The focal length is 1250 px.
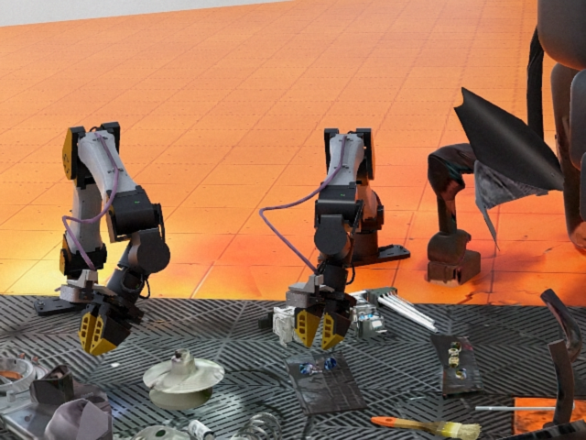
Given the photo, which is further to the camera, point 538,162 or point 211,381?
point 538,162

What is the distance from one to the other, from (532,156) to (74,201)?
2.845ft

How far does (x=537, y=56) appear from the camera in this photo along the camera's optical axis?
2.675m

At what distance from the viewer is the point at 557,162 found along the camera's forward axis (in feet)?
7.627

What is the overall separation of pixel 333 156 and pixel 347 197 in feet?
0.479

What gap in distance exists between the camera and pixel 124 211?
2.093 metres

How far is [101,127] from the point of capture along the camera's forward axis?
2.275 meters

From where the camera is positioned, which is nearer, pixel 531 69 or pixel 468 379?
pixel 468 379

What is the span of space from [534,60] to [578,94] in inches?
16.28

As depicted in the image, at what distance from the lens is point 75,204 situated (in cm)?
239.9

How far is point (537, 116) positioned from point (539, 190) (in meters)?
0.636

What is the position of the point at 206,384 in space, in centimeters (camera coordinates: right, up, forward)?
(-14.1, -26.9, 204.6)

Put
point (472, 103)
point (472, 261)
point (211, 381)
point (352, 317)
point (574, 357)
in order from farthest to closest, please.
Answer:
point (472, 261), point (352, 317), point (472, 103), point (211, 381), point (574, 357)

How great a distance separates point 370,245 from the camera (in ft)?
8.916

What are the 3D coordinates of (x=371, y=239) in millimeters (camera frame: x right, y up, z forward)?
(170, -43, 2715)

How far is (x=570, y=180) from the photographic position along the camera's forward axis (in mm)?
2561

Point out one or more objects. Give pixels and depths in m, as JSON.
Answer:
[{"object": "round pulley assembly", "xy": [186, 390], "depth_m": 2.030}, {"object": "coil spring", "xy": [272, 418], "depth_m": 1.921}]

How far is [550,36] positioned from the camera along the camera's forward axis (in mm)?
2387
